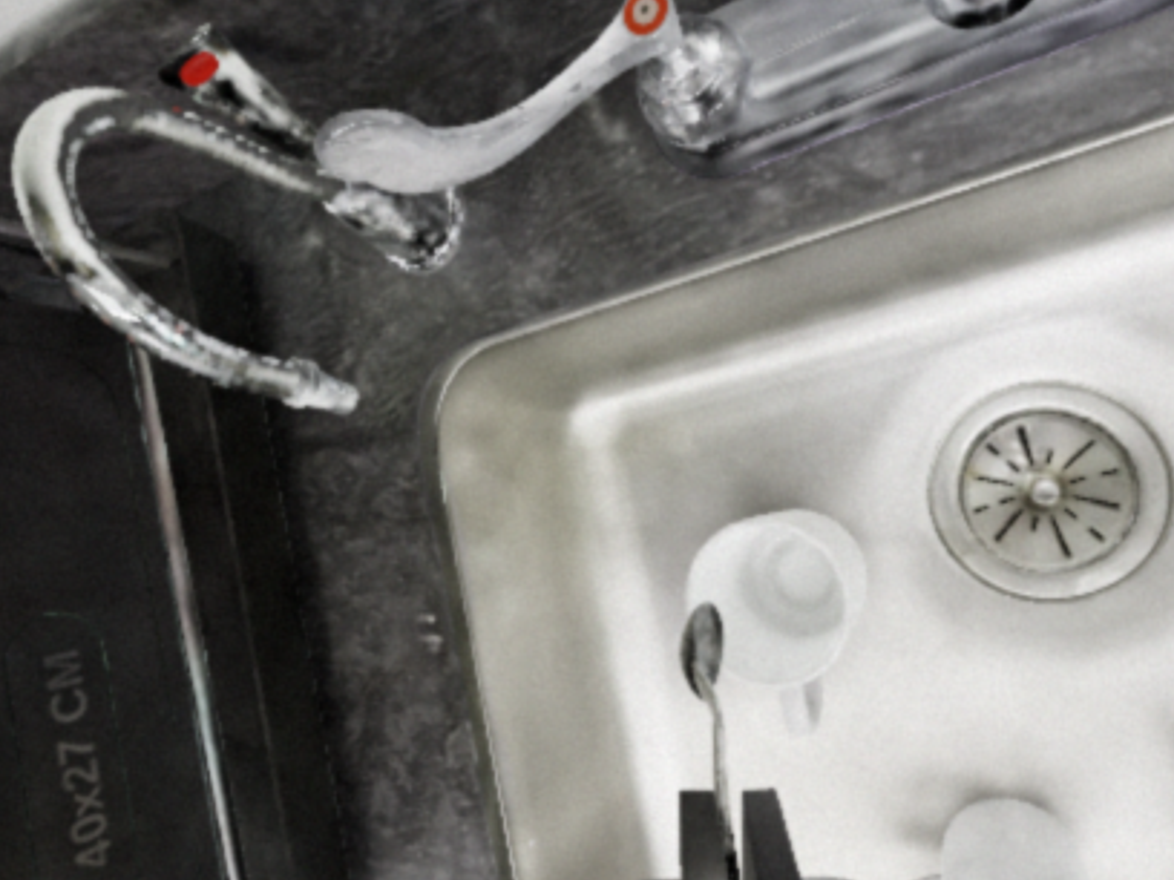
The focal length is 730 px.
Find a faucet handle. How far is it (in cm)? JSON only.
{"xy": [384, 162], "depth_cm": 22.5}
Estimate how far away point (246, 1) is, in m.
0.269
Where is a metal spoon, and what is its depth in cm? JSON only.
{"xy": [706, 631], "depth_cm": 29.3}
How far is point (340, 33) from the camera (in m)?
0.295
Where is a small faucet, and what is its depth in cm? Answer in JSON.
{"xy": [435, 220], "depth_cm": 31.6}
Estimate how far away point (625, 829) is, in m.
0.420
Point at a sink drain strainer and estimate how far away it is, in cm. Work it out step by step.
Location: (1025, 493)
Endpoints: (1048, 411), (1048, 571)
Apparent size = 571 - 411 = 160 px
Real size ≈ 8.5 cm
Depth = focal length · real size / apparent size = 730 · 8.5 / 160 = 38.8 cm
